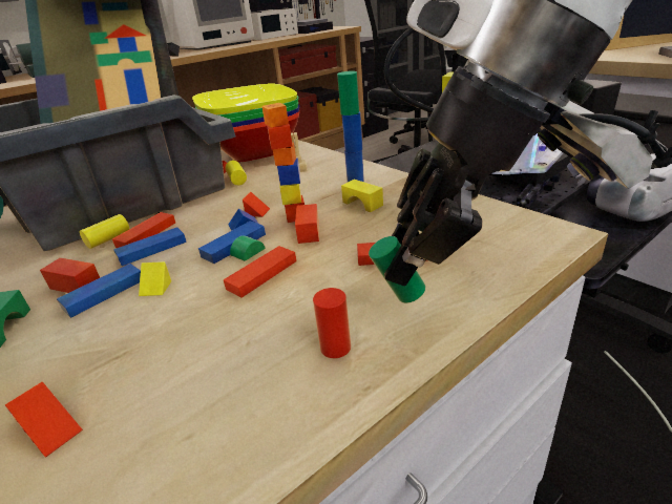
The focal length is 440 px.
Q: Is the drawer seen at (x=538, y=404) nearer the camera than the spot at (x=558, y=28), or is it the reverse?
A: The spot at (x=558, y=28) is closest.
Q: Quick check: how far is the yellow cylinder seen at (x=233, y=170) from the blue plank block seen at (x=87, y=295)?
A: About 14.0 in.
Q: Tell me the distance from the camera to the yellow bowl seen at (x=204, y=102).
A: Approximately 37.1 in.
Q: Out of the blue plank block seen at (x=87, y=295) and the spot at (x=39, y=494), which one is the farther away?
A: The blue plank block seen at (x=87, y=295), it's more distant.
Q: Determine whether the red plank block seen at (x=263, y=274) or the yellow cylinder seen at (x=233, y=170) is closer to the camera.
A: Pretty sure it's the red plank block.
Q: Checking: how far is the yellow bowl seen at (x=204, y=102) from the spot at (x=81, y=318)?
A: That's roughly 23.7 in.
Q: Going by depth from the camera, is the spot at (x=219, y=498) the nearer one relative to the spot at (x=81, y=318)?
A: Yes
